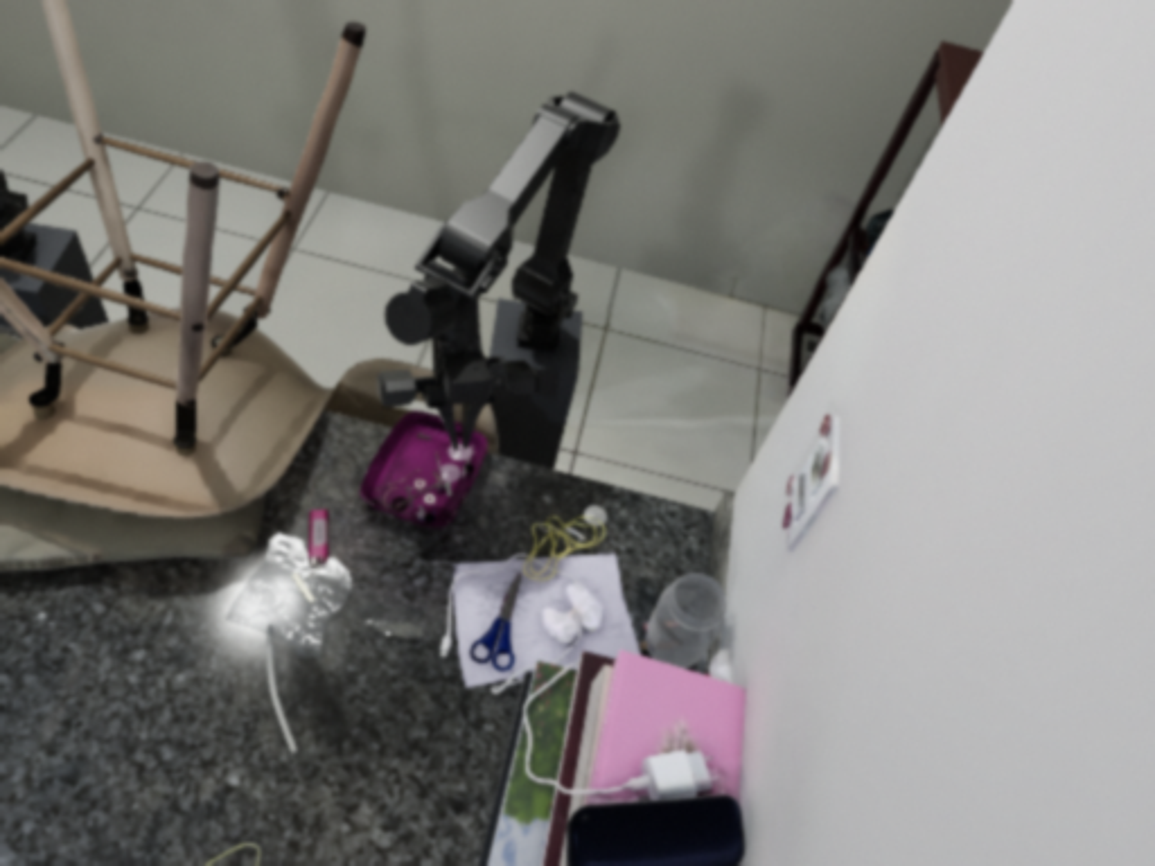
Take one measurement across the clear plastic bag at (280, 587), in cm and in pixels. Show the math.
Actual size ≈ 10.9 cm
Opposite edges: (253, 573), (331, 615)
Size in the image = √((331 − 253)² + (615 − 573)²) = 89 px
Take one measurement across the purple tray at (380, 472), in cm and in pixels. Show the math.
Actual size ≈ 13.5 cm
Opposite edges: (379, 447), (468, 492)
Size in the image = √((468 − 379)² + (492 − 447)²) = 100 px
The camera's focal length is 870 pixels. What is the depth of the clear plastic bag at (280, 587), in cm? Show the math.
Depth = focal length × actual size ÷ size in the image = 870 × 10.9 ÷ 89 = 106.6 cm
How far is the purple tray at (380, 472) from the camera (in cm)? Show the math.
Depth = focal length × actual size ÷ size in the image = 870 × 13.5 ÷ 100 = 117.5 cm
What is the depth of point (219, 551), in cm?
104.1
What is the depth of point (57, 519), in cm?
101.3
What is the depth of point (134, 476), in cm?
104.4
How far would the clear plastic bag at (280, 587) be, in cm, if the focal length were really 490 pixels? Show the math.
Depth = focal length × actual size ÷ size in the image = 490 × 10.9 ÷ 89 = 60.0 cm
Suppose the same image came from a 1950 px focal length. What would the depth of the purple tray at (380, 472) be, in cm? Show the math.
Depth = focal length × actual size ÷ size in the image = 1950 × 13.5 ÷ 100 = 263.2 cm
